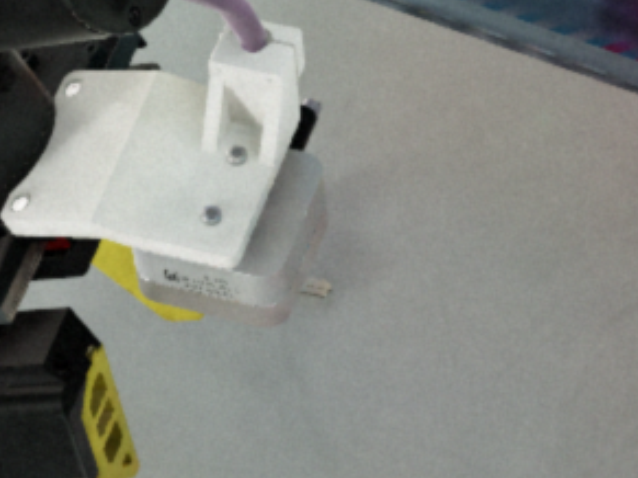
- Say the depth of point 586,38.
- 1.46 meters
- How far does the camera sit from point 395,395?
- 1.29 meters
- What's the range from the camera to point 60,476?
- 1.16 meters
- What's the straight distance from point 66,126 over to point 586,38?
- 0.36 meters
- Is point 443,220 more remote from the camera than point 1,365? (Y/N)
- Y
- I need to know which of point 66,126 and point 391,95 is farther from the camera.
- point 391,95
- Calculate the distance from point 60,476 to point 443,220.
- 0.22 meters
